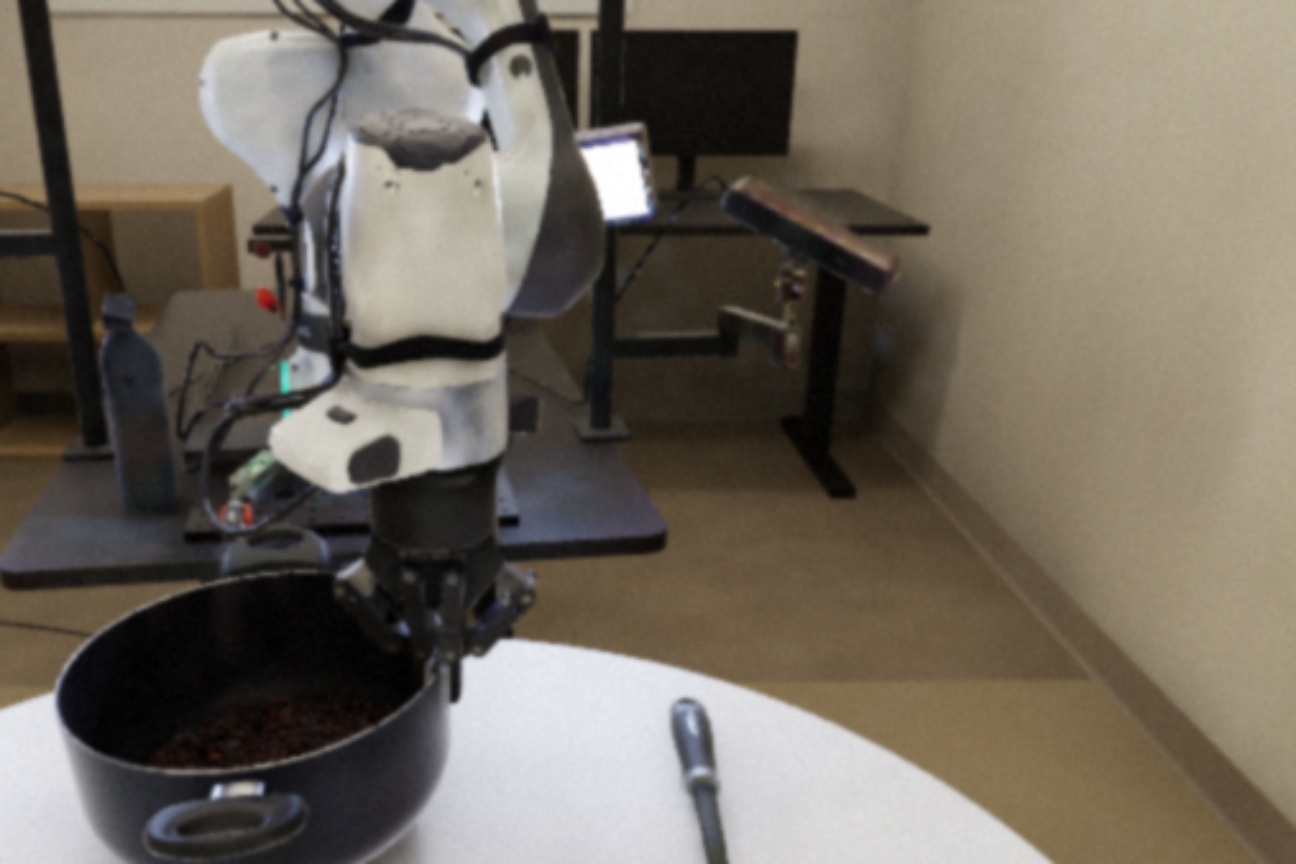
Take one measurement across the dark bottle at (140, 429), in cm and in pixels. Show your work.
True span: about 20.4 cm
Opposite edges: (120, 294), (153, 508)
Span in pixels = sqrt((153 - 120)^2 + (508 - 294)^2) = 217 px
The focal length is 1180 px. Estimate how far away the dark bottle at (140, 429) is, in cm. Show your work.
Distance from the camera = focal length * true span / span in pixels = 1180 * 20.4 / 217 = 110.9 cm
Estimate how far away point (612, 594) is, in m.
2.722
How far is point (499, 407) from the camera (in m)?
0.648
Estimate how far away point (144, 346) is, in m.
1.075
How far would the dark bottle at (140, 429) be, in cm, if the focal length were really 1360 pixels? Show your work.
Distance from the camera = focal length * true span / span in pixels = 1360 * 20.4 / 217 = 127.9 cm
